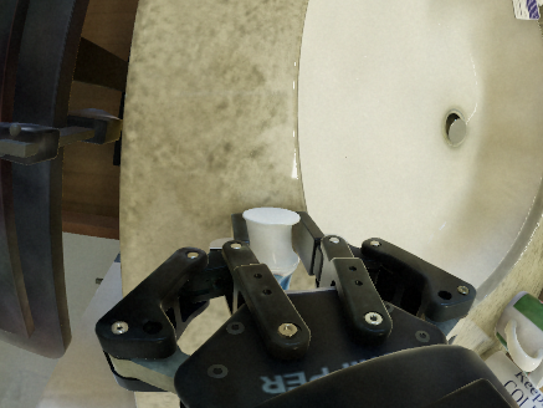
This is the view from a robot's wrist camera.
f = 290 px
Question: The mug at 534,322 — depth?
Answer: 233 mm

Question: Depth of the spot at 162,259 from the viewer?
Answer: 176 mm

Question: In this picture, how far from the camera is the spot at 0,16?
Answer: 97 mm

